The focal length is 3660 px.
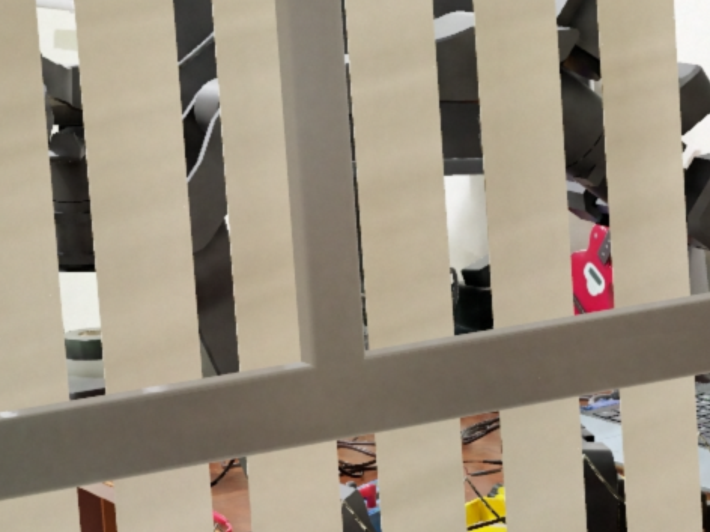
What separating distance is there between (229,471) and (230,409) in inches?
56.55

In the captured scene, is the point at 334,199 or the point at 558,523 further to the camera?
the point at 558,523

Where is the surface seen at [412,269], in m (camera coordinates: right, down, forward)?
(0.030, 0.002, 1.901)

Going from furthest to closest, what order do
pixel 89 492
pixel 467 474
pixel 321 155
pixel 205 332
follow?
pixel 89 492, pixel 467 474, pixel 205 332, pixel 321 155

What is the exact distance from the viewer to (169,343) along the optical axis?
1847 millimetres

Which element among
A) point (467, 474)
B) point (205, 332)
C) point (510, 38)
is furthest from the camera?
point (467, 474)

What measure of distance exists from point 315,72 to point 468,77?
0.65 metres

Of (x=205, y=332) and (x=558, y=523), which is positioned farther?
(x=205, y=332)

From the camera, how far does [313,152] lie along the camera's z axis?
178.5cm

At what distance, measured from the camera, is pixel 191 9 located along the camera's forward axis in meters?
3.63

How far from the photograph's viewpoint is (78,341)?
342.4 centimetres

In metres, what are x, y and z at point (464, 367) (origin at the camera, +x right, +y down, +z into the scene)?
(0.055, 0.051, 1.839)

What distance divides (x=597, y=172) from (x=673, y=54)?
20.12 inches

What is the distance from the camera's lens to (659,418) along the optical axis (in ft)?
6.50

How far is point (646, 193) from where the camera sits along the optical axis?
6.423 feet

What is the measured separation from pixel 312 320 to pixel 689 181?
71.5 cm

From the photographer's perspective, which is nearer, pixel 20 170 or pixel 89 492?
pixel 20 170

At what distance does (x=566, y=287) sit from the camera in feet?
6.42

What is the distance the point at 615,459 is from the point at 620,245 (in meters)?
1.13

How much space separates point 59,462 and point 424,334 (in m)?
0.25

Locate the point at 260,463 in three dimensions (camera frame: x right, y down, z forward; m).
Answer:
(-0.048, 0.101, 1.860)

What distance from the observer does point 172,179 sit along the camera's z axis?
1.84 meters

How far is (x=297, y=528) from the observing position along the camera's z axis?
1887 mm
